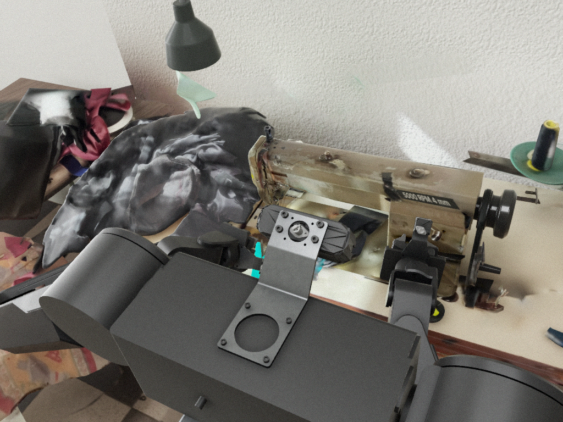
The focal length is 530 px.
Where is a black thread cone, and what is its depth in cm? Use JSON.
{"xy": [541, 155], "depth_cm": 114.1}
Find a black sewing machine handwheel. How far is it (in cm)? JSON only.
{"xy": [503, 214], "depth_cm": 93.0}
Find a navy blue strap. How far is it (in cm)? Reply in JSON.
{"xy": [69, 166], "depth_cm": 147.3}
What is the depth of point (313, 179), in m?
1.068
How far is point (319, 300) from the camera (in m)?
0.493
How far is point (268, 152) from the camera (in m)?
1.088
